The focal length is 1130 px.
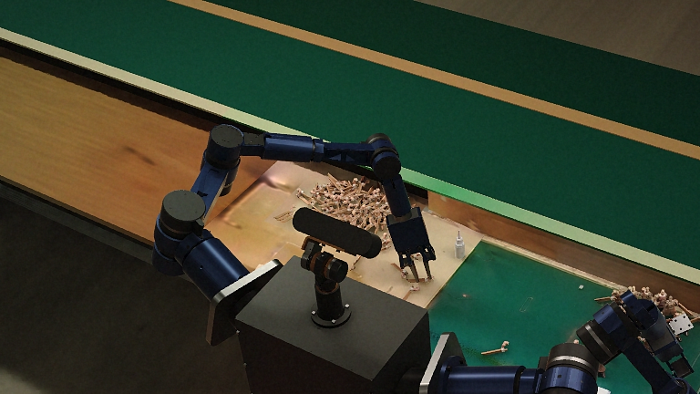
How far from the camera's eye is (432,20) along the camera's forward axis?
3601mm

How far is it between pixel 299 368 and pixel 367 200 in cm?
101.9

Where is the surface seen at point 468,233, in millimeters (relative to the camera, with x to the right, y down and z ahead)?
(295, 92, 2834)

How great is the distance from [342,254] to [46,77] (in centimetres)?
128.4

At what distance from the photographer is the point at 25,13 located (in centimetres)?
368.1

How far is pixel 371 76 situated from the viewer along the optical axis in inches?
127.55

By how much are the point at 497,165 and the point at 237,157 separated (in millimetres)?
764

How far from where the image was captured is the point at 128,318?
147.40 inches

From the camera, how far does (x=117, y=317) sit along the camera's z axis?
12.310ft

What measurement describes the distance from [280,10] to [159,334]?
1.130m

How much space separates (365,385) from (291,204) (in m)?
1.161

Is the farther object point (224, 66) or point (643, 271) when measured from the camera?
point (224, 66)

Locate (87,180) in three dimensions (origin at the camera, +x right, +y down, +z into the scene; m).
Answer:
(-0.724, -0.047, 3.130)

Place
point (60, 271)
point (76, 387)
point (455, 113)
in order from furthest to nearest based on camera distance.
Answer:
point (60, 271) > point (76, 387) > point (455, 113)

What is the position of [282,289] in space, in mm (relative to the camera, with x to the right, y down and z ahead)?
(-121, 165, 2024)

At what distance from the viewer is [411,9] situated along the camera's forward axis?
3.662 m

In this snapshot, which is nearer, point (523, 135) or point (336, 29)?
point (523, 135)

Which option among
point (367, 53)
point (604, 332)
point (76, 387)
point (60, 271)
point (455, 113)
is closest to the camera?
point (604, 332)

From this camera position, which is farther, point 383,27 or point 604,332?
point 383,27

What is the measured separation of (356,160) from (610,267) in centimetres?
65.2

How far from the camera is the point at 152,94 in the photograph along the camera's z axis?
337.3cm

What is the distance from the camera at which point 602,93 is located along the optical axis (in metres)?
3.231

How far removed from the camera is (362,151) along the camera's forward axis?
2.510 meters
